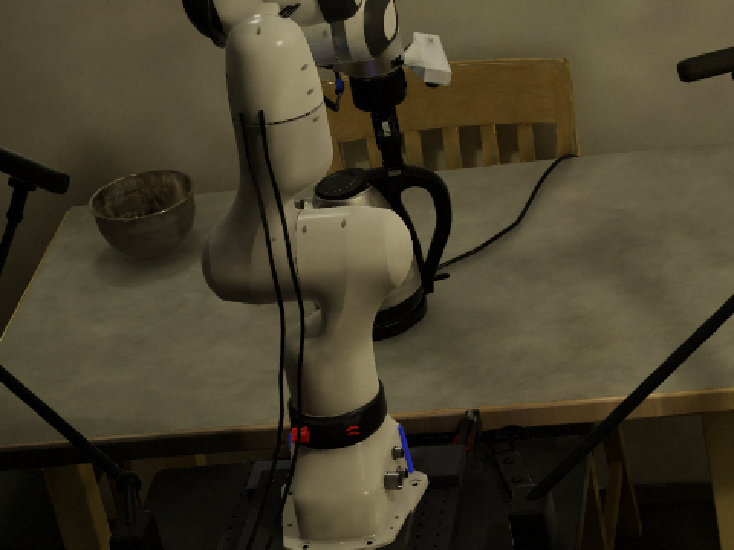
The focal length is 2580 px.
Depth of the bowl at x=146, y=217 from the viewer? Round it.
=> The depth of the bowl at x=146, y=217 is 3.9 m.
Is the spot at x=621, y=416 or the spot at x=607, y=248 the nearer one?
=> Of the spot at x=621, y=416 and the spot at x=607, y=248, nearest the camera position is the spot at x=621, y=416.
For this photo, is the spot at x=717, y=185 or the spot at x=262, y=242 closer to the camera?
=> Of the two, the spot at x=717, y=185 and the spot at x=262, y=242, the one nearest the camera is the spot at x=262, y=242.
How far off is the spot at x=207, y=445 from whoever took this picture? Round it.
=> The range from the camera to the spot at x=207, y=445 is 3.5 m.
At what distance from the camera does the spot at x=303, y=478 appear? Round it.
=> The image puts the spot at x=303, y=478 at a depth of 3.1 m.
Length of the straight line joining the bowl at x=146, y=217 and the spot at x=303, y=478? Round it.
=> The distance separating the bowl at x=146, y=217 and the spot at x=303, y=478 is roughly 0.9 m.
